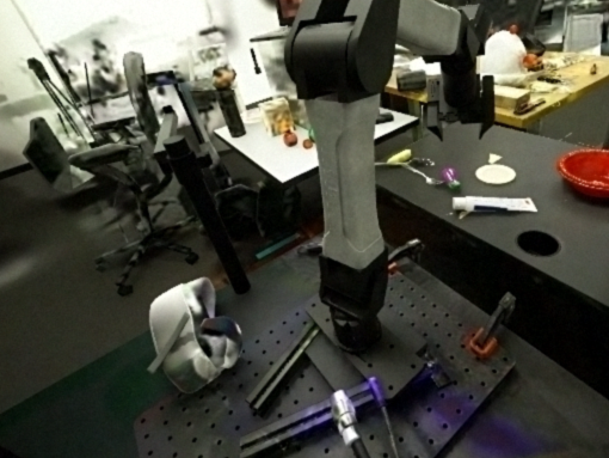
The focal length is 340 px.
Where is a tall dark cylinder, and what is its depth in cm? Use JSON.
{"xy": [228, 110], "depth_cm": 160.1}
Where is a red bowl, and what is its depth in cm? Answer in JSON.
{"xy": [591, 171], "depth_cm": 83.9}
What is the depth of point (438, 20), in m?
0.432
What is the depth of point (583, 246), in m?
0.657
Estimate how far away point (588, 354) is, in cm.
62.9
